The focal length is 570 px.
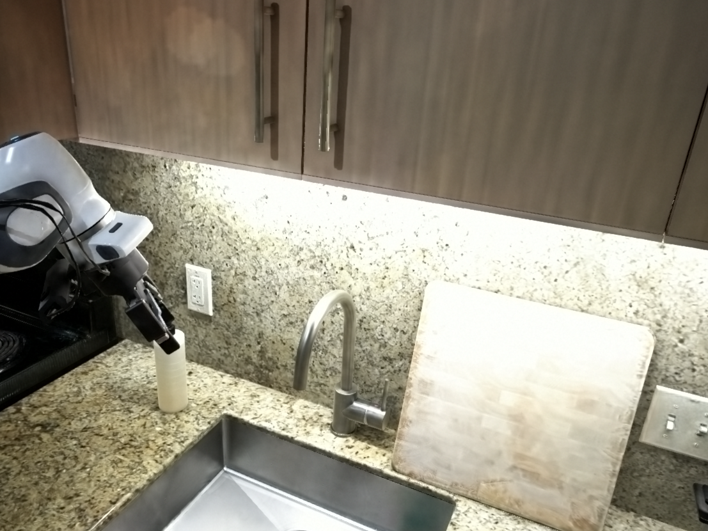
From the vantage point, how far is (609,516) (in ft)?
3.387

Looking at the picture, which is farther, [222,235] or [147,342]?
[147,342]

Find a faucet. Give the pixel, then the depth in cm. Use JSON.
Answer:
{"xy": [343, 295], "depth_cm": 101.2}

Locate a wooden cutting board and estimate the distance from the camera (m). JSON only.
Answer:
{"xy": [547, 461], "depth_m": 0.986}

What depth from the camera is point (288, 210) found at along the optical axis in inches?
44.86

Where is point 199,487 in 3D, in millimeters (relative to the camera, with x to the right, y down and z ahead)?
(-329, 474, 1206)

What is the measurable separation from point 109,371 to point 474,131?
1.069 meters

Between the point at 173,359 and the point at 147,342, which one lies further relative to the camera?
the point at 147,342

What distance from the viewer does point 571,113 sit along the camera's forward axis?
60.7cm

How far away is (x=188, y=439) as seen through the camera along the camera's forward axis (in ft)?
3.737

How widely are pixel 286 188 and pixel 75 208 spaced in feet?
1.544

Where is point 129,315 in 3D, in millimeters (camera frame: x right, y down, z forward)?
(-302, 68, 762)

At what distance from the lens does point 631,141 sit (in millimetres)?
592

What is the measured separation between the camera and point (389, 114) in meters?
0.687

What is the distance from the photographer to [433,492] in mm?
1065

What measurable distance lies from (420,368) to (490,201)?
468 millimetres

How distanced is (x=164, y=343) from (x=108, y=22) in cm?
46.5

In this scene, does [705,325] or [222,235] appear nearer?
[705,325]

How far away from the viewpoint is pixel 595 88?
1.936 feet
